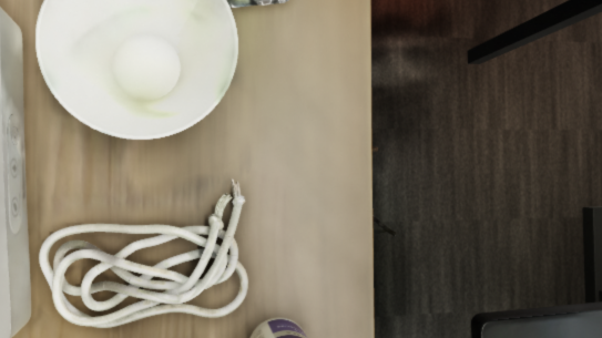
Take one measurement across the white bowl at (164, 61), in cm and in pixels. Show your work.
Physical span: about 12.4 cm
Opposite edges: (35, 42), (238, 42)
Apparent span = 238 - 35 = 203 px
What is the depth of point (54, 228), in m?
0.325
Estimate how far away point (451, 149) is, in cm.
150.5
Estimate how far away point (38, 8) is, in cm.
32.6
